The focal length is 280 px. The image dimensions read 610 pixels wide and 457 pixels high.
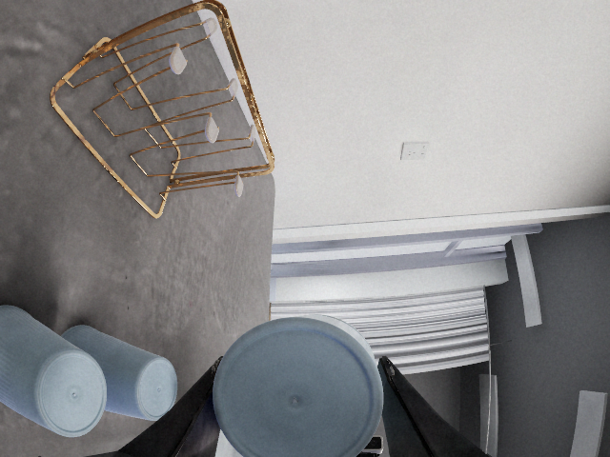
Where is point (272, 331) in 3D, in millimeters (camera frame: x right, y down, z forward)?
(-11, 34, 90)

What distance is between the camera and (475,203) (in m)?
1.197

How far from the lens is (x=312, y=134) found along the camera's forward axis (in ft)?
2.693

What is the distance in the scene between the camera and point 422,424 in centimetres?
6.8

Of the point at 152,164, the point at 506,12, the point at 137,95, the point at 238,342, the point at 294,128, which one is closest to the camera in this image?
the point at 238,342

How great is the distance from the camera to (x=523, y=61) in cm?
48.8

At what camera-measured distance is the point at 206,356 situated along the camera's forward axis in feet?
1.521

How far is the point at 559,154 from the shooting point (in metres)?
0.796

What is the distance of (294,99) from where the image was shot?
692mm

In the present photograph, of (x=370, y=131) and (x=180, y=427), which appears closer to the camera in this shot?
(x=180, y=427)

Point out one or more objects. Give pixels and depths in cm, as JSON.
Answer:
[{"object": "blue cup", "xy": [314, 381], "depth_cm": 8.2}, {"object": "gold wire cup holder", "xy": [209, 25], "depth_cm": 22.8}]

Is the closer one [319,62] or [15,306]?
[15,306]

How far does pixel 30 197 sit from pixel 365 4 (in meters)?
0.623

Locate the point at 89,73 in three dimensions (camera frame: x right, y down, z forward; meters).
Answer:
(-0.242, -0.174, 0.219)

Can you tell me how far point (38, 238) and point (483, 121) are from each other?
102.0 cm

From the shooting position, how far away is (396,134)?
31.89 inches

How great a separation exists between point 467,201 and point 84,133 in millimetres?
1385

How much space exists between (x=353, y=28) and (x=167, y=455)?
674mm
